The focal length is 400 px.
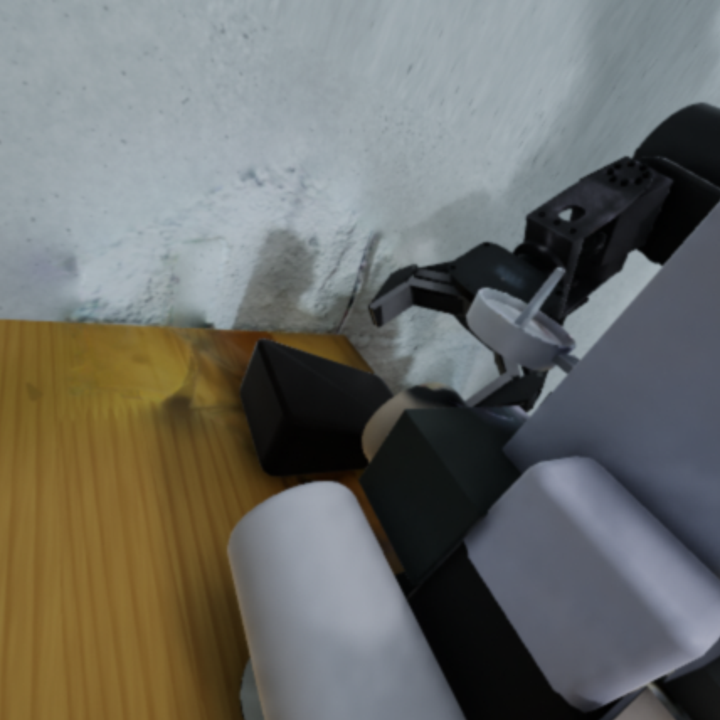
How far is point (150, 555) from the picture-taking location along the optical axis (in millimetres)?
183

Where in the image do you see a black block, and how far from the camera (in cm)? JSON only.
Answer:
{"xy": [323, 434], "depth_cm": 23.7}

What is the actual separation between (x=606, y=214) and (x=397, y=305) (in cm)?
15.9

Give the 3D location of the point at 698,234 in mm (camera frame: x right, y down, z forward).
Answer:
(97, -36, 121)

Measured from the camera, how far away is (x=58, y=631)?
0.149 metres

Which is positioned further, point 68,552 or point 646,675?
point 68,552

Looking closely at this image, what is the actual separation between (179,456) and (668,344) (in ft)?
0.755

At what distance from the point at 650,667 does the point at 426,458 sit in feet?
0.246

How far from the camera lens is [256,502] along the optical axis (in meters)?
0.229

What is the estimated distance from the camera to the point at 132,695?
0.478 ft

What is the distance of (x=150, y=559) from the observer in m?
0.182

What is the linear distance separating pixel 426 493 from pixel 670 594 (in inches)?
2.74

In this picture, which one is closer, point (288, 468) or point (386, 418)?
point (386, 418)

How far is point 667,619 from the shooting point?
3.81 inches

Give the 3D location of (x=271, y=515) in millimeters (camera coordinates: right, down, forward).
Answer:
(-33, 56, 146)

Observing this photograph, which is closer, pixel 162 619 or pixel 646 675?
pixel 646 675

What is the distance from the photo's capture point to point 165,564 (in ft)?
0.601

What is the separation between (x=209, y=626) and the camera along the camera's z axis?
0.567 feet
